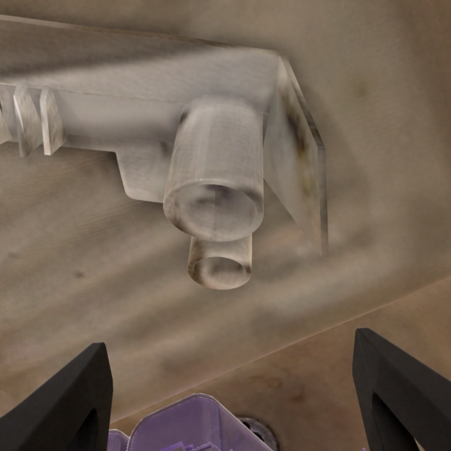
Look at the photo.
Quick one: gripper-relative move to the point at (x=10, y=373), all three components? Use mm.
104 left; 93 down; 93 forward
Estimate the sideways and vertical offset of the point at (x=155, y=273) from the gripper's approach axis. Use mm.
28 left; 31 down
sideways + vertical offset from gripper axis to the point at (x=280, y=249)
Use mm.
24 right; 18 down
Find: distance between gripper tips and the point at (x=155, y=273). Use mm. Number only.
93
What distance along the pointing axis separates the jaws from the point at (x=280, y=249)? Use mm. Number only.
81
